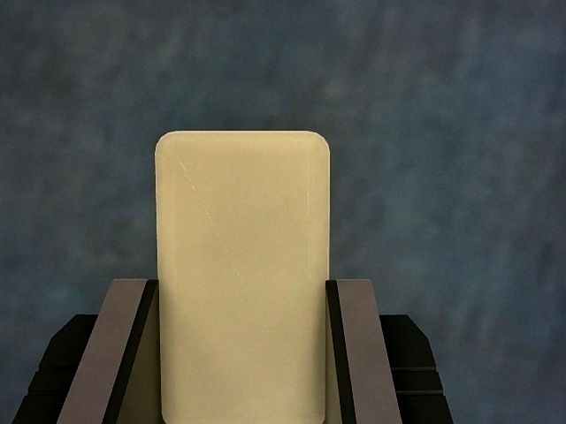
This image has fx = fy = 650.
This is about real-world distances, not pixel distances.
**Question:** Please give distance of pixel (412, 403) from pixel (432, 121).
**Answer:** approx. 0.081 m

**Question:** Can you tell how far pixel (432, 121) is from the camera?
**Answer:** approx. 0.146 m

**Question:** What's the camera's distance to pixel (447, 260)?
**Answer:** approx. 0.150 m

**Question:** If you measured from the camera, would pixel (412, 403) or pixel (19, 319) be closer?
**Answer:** pixel (412, 403)

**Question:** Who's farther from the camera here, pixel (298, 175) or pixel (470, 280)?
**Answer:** pixel (470, 280)

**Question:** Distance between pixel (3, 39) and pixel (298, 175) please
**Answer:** approx. 0.090 m

